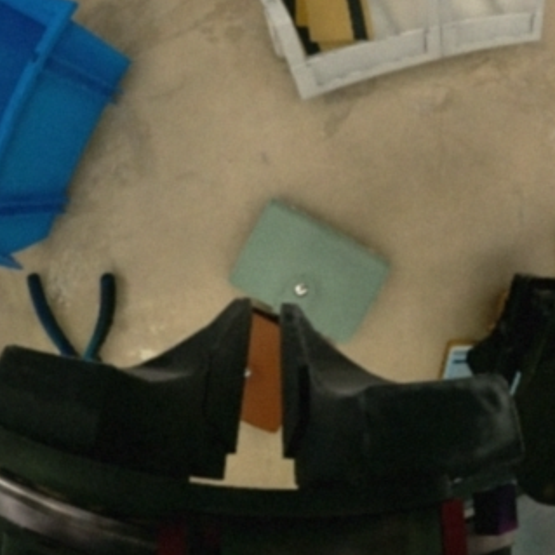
[INFO] the blue plastic bin located at column 9, row 187 ahead of fingertips along the tool axis: 3.6 inches.
[INFO] remaining end effector advance to the green card holder located at column 347, row 293: 2.3 inches.
[INFO] the blue plastic bin located at column 9, row 187 L/R of the jaws: Left.
[INFO] gripper lateral delta to the green card holder located at column 347, row 293: 2.2 inches to the right.
